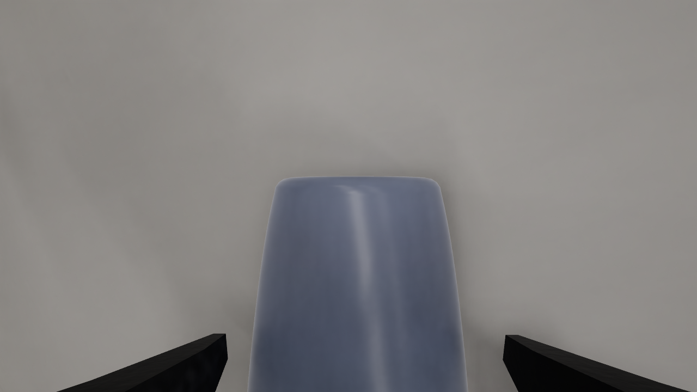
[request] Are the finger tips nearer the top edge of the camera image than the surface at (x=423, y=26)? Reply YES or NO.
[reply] NO
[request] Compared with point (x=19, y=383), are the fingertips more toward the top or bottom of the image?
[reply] top
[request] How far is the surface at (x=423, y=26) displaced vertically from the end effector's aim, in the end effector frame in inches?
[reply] 4 inches up
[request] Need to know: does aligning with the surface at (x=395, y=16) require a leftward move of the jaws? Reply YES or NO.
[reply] NO
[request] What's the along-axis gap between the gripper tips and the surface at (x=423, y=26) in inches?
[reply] 2 inches
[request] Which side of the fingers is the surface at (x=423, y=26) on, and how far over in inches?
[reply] 1 inch to the right
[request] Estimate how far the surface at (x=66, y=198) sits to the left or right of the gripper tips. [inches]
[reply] 7 inches to the left
